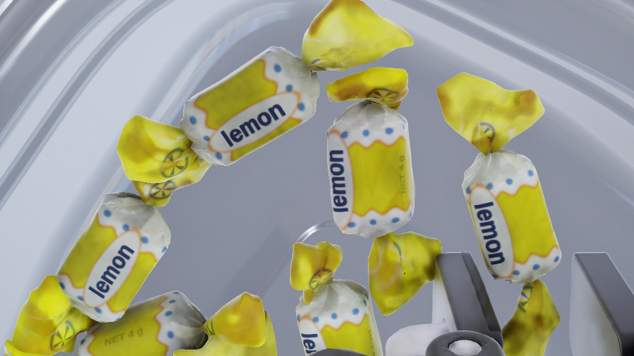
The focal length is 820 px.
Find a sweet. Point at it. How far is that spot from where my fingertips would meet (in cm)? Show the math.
Where the fingertips would meet: at (521, 295), depth ≈ 16.9 cm
Sweet: at (528, 248), depth ≈ 15.4 cm
Ahead = object depth − fingertip depth = 15.4 − 16.9 = -1.5 cm
Right of the fingertips ≈ -0.2 cm
Down from the fingertips ≈ -1.1 cm
Distance = √(ahead² + right² + down²) = √((-1.5)² + (-0.2)² + (-1.1)²) = 1.9 cm
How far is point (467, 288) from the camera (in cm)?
14.9
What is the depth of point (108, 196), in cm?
15.8
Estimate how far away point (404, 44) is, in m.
0.146
